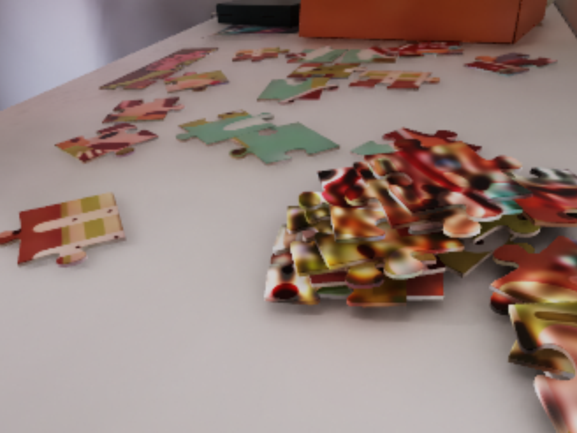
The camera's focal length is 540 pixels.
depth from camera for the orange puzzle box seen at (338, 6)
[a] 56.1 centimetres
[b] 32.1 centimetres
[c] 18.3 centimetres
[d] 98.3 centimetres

a

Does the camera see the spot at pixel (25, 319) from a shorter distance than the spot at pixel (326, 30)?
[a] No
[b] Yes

b

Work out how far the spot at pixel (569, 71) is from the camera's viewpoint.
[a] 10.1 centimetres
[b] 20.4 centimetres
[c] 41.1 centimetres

c

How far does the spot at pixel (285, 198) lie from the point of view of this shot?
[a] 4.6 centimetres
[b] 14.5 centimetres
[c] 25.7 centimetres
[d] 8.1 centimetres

c

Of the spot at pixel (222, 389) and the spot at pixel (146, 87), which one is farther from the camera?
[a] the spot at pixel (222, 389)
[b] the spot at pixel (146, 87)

b

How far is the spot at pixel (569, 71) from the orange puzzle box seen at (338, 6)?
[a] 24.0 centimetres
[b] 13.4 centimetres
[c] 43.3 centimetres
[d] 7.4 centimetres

a

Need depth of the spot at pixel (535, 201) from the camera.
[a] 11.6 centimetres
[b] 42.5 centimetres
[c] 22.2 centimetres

c

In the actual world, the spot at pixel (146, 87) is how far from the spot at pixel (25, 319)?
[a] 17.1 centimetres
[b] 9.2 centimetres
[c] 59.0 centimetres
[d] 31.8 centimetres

d

